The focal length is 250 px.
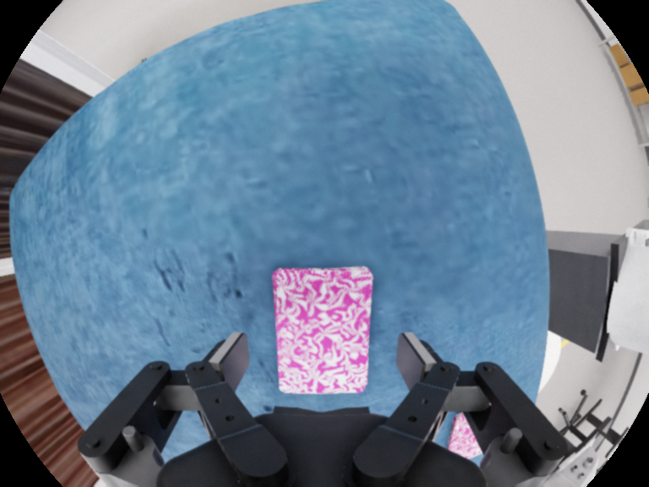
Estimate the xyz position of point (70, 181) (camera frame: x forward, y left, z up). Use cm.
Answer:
(13.5, 23.6, 5.8)

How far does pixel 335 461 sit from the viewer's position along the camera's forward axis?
0.146 ft

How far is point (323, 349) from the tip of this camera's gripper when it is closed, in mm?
13

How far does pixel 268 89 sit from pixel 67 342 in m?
0.32

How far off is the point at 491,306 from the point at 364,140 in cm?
14.9

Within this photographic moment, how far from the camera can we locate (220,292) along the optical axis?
5.72 inches

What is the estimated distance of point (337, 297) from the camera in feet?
0.47

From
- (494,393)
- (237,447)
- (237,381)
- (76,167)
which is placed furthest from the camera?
(76,167)

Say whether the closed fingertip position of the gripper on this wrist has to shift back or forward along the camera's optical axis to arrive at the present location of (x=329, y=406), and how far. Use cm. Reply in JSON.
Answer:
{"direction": "forward", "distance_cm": 2.0}

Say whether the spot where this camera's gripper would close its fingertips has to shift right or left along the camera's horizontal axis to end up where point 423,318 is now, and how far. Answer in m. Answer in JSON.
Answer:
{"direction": "right", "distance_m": 0.067}

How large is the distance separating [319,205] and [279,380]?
0.382 feet

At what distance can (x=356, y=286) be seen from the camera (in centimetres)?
14.1

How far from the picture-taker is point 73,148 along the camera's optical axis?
133mm

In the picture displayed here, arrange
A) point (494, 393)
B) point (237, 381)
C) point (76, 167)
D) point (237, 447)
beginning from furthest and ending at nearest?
1. point (76, 167)
2. point (237, 381)
3. point (494, 393)
4. point (237, 447)

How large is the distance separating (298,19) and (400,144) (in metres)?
0.13

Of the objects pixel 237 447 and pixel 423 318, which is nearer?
pixel 237 447

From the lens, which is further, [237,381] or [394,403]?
[394,403]

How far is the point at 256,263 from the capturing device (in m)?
0.14

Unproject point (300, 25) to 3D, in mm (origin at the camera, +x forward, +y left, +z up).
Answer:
(132, 18, 162)

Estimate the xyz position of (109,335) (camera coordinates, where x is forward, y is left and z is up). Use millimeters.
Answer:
(147, 188, -80)

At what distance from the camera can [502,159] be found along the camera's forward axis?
14.2 cm

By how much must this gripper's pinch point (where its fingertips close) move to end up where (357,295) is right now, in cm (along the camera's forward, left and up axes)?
(0.8, -2.1, 2.8)

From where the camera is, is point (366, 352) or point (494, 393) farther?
point (366, 352)

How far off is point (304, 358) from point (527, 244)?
7.36 inches

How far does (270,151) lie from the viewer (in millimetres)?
140

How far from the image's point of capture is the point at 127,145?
13.6cm

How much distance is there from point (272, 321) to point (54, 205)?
25.3cm
